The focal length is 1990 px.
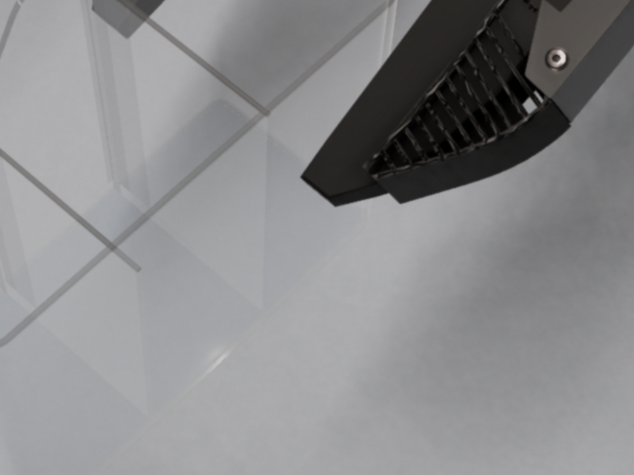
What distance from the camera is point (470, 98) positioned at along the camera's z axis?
0.451m

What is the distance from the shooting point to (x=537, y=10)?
1.472 feet

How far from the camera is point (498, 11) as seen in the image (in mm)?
451

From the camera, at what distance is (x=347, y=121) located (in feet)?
1.511

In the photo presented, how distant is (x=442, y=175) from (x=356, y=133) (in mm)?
22

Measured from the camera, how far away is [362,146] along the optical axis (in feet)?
1.504

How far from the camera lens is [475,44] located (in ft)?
1.480

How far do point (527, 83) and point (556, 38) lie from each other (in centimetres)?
1.8

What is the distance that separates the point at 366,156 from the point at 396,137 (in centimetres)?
1.1

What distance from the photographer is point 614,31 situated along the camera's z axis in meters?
0.449

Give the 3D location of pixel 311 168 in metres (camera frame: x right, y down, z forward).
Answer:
(-0.001, -0.016, 0.462)

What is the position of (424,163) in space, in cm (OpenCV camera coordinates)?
(2.4, -1.7, 44.7)

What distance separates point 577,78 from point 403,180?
0.046 meters

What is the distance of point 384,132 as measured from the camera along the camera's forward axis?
45.7cm

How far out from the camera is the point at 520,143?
0.455m

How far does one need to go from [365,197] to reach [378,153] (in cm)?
1.7

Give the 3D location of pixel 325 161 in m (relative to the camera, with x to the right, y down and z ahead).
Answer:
(0.002, -0.018, 0.461)

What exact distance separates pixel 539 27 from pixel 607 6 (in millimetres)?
16
